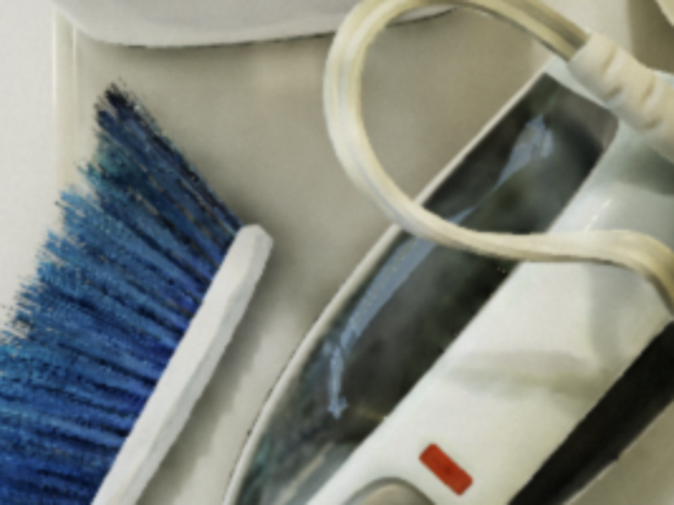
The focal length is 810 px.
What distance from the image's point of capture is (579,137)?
230 millimetres

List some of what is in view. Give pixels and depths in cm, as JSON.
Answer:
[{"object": "iron", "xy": [551, 372], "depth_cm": 17.5}]

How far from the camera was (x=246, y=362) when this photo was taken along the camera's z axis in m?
0.312

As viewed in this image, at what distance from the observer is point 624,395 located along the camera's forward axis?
0.241m

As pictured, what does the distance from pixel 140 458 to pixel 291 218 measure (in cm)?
10.5

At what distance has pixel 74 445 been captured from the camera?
0.927 feet

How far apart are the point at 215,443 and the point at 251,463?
3.9 centimetres

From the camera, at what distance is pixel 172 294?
287 mm

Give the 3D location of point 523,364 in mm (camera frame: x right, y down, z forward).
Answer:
(41, 25, 176)

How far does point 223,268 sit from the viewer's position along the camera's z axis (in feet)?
0.930

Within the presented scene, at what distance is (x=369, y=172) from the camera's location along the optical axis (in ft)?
0.467

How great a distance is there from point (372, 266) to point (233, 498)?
0.307 feet

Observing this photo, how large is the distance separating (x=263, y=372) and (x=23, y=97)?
14.5 centimetres

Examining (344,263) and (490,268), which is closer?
(490,268)

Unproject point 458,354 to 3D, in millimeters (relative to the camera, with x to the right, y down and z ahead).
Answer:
(27, 23, 180)

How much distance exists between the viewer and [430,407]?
0.588ft
